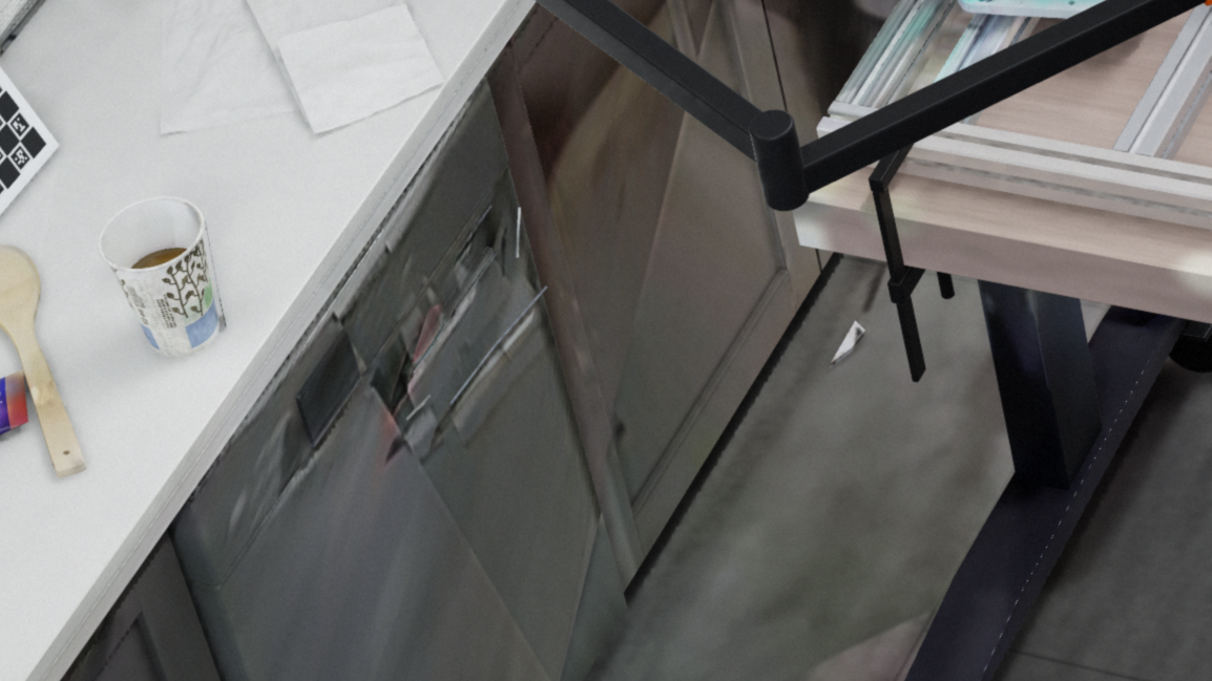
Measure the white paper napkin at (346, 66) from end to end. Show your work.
Actual size ≈ 12.2 cm
Opposite edges: (295, 88), (421, 35)
Size in the image = √((421 − 295)² + (88 − 35)²) = 137 px
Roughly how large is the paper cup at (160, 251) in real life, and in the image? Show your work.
Actual size ≈ 13.3 cm
Opposite edges: (133, 203), (211, 341)
Size in the image = √((211 − 133)² + (341 − 203)²) = 159 px
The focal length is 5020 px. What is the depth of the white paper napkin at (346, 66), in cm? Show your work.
Depth = focal length × actual size / size in the image = 5020 × 12.2 / 137 = 447.0 cm
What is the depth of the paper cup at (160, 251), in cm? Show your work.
Depth = focal length × actual size / size in the image = 5020 × 13.3 / 159 = 419.9 cm
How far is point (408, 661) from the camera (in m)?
4.497
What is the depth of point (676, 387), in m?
4.951
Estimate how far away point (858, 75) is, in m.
4.364
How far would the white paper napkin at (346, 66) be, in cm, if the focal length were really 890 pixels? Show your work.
Depth = focal length × actual size / size in the image = 890 × 12.2 / 137 = 79.3 cm
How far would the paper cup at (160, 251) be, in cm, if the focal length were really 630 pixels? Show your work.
Depth = focal length × actual size / size in the image = 630 × 13.3 / 159 = 52.7 cm
